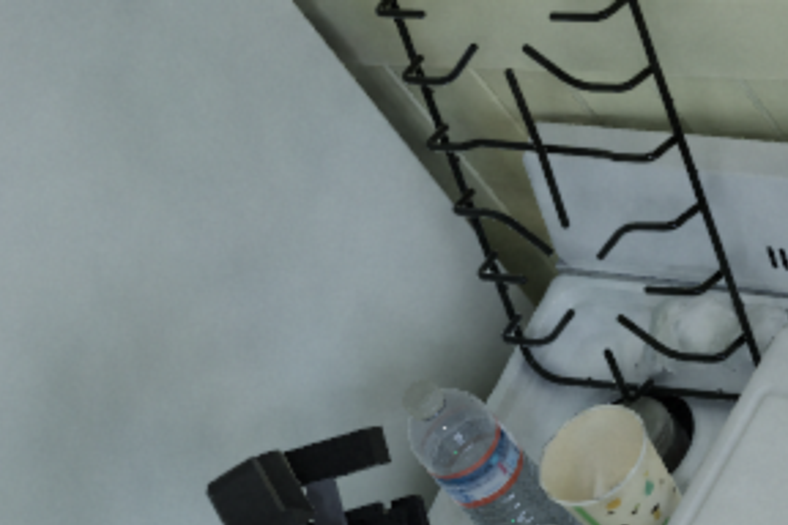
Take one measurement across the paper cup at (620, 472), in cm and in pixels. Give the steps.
Actual size: about 7.9 cm
Edges: (580, 521), (648, 440)
Size in the image = sqrt((648 - 580)^2 + (521 - 440)^2) = 106 px
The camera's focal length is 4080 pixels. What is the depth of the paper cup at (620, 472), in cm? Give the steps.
Depth = focal length * actual size / size in the image = 4080 * 7.9 / 106 = 304.1 cm
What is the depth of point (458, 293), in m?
3.202
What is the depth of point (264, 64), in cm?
300.9
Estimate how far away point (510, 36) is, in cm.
303.8
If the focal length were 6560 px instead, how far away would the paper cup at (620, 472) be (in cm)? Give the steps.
Depth = focal length * actual size / size in the image = 6560 * 7.9 / 106 = 488.9 cm
